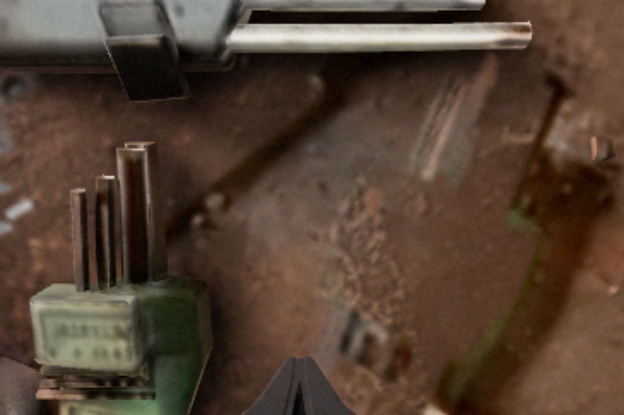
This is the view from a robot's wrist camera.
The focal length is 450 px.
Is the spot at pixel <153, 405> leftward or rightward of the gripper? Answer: left
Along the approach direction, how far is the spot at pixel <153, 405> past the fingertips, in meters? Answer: 0.03 meters
